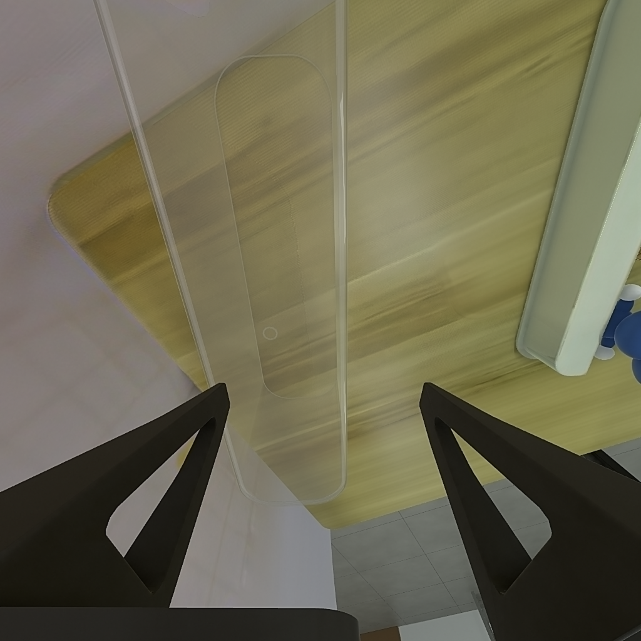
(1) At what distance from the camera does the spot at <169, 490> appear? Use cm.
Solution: About 8.4 centimeters
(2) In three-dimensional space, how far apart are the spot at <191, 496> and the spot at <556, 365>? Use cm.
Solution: About 32.6 centimeters
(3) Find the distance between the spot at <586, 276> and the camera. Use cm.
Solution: About 20.6 centimeters
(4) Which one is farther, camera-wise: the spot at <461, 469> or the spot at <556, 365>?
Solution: The spot at <556, 365>
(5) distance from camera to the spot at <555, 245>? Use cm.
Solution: About 22.8 centimeters
